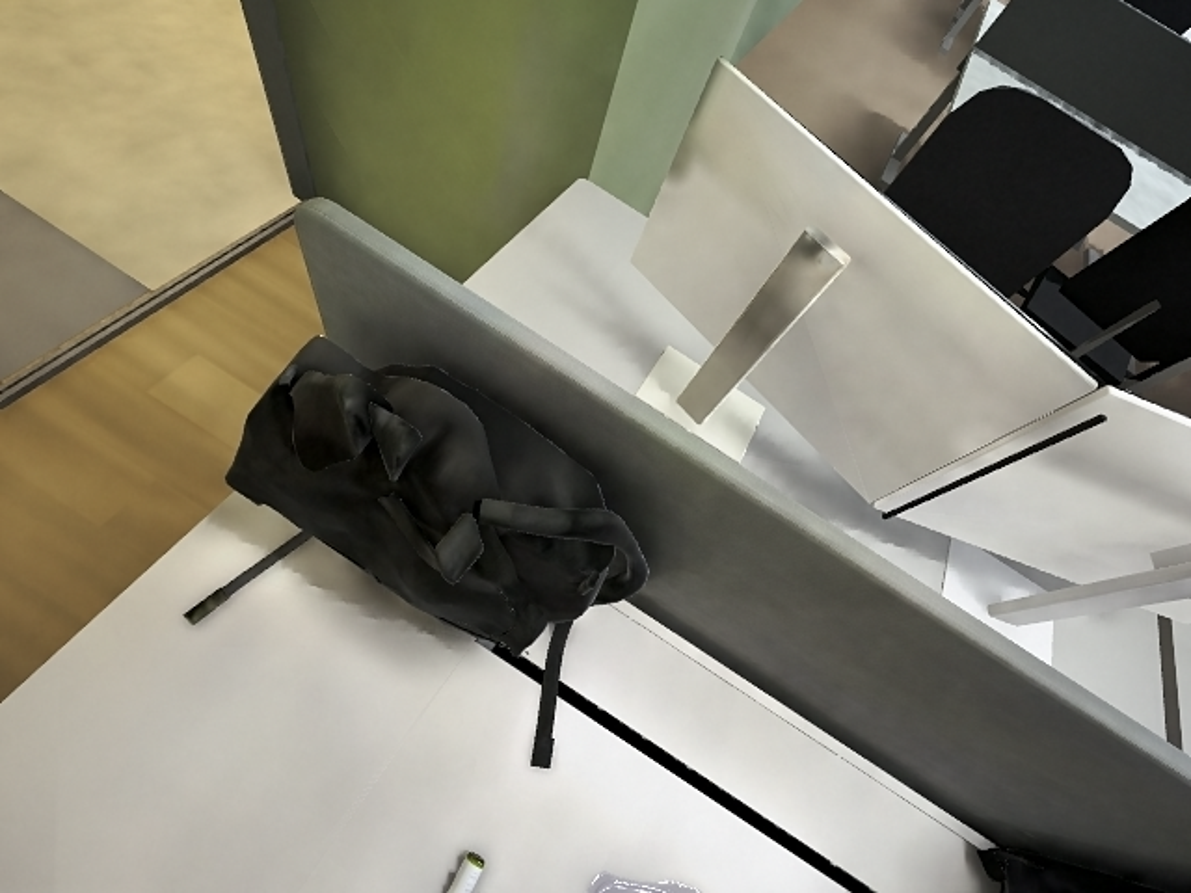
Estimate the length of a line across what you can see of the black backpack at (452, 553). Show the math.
Real size ≈ 39.4 cm
Edge pixels: (232, 462), (587, 609)
Size in the image = √((587 - 232)² + (609 - 462)²) = 384 px
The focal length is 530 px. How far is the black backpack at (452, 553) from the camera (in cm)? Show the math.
Depth = focal length × real size / size in the image = 530 × 39.4 / 384 = 54.4 cm
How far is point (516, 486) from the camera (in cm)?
51.9
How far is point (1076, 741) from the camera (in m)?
0.528
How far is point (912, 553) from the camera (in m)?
1.021
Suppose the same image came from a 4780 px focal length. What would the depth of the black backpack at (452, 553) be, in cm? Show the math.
Depth = focal length × real size / size in the image = 4780 × 39.4 / 384 = 490.4 cm
